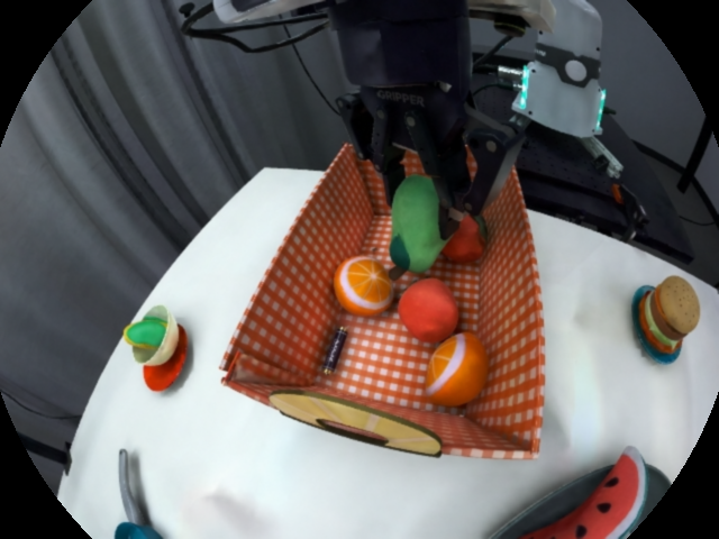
**Question:** Across, is the red plush fruit @ column 418, row 303 bigger than 3.3 cm? (yes/no)
**Answer:** yes

